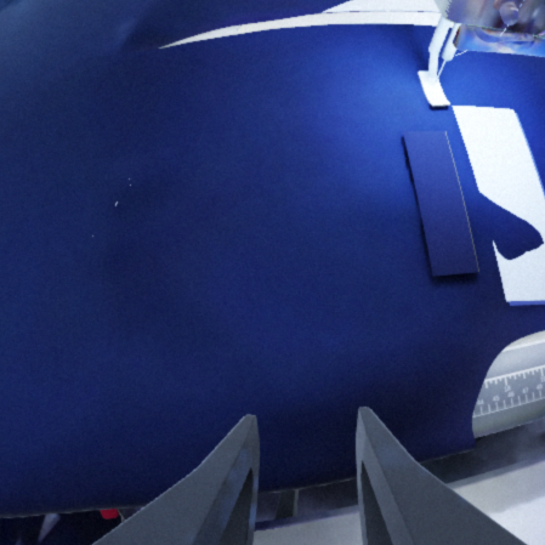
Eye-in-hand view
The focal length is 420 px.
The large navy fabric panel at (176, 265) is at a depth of 23.0 centimetres.
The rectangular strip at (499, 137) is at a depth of 23.6 centimetres.
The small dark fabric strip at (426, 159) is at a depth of 23.2 centimetres.
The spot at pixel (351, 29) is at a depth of 26.9 centimetres.
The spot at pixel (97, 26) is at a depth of 29.4 centimetres.
